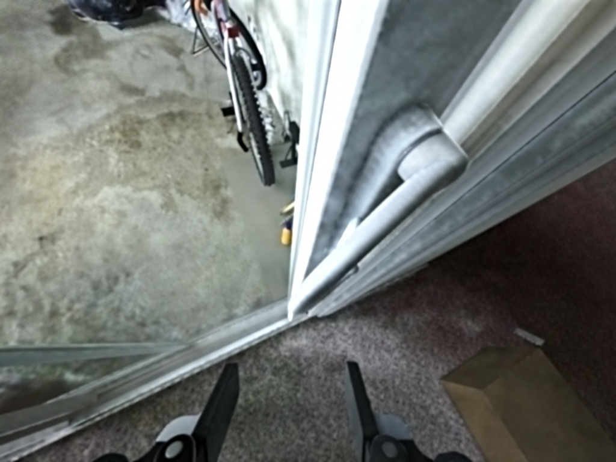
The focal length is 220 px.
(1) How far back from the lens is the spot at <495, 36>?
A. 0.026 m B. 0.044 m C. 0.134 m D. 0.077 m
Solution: D
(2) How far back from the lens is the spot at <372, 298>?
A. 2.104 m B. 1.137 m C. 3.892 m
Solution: B
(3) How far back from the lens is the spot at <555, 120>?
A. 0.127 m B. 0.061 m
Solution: A
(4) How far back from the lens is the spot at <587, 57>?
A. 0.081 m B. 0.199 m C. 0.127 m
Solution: A
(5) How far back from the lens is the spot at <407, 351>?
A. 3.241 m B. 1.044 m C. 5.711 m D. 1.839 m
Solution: B
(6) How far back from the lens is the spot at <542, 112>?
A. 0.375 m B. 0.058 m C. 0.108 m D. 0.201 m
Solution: C
